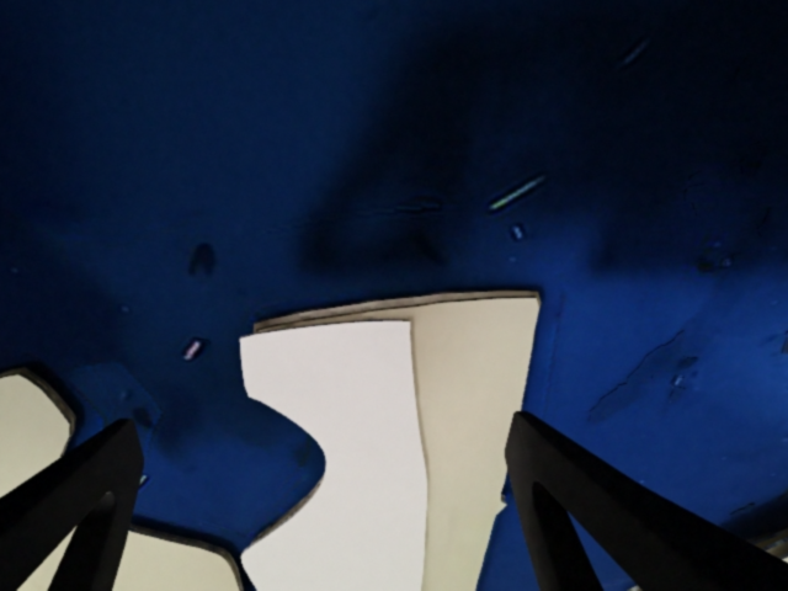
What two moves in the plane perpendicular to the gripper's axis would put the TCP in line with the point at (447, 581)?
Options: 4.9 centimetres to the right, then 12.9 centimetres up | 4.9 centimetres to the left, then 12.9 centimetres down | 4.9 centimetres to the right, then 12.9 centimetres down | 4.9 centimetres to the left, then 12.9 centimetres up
4.9 centimetres to the right, then 12.9 centimetres down
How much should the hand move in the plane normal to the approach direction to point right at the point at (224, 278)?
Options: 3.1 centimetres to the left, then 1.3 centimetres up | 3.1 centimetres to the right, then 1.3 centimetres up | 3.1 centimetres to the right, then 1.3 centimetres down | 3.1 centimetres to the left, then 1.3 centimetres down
3.1 centimetres to the left, then 1.3 centimetres up
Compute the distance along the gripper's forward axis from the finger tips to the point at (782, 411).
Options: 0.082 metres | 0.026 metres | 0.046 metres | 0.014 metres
0.046 metres
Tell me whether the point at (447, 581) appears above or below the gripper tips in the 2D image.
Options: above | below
below
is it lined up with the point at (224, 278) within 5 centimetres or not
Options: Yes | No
Yes
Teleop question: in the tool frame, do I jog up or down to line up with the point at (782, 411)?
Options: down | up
down
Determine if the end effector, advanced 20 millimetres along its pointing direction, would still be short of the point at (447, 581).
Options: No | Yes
Yes
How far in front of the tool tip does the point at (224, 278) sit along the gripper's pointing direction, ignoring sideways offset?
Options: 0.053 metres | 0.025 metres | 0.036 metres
0.053 metres
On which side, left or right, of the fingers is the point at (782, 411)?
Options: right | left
right
